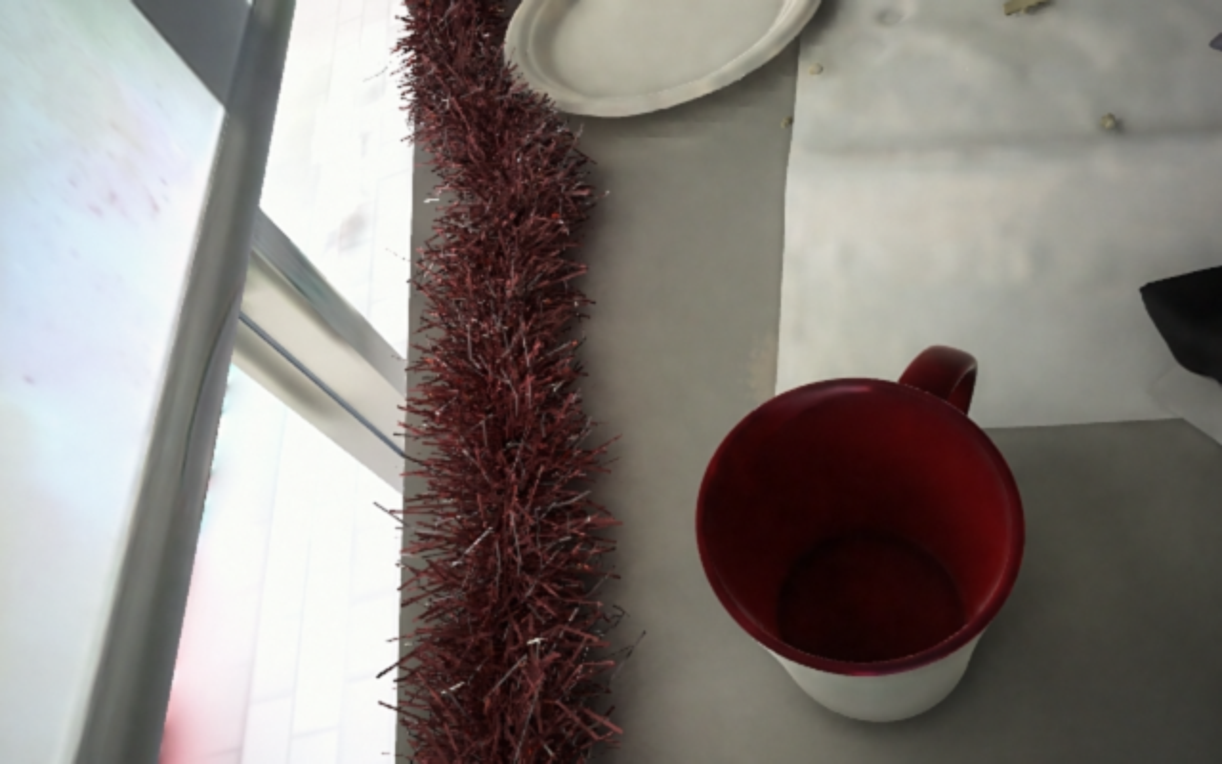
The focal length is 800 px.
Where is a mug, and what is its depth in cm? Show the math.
Position in the image: (919, 514)
Edge pixels: (813, 382), (920, 712)
Size in pixels = sqrt((920 - 813)**2 + (712 - 382)**2) = 347 px
True size ~ 11.5 cm
Distance = focal length * true size / size in pixels = 800 * 11.5 / 347 = 26.5 cm
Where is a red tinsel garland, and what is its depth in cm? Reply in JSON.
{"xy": [499, 306], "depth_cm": 40.9}
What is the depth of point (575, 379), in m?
0.414
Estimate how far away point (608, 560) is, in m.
0.356
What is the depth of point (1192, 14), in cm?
40.8
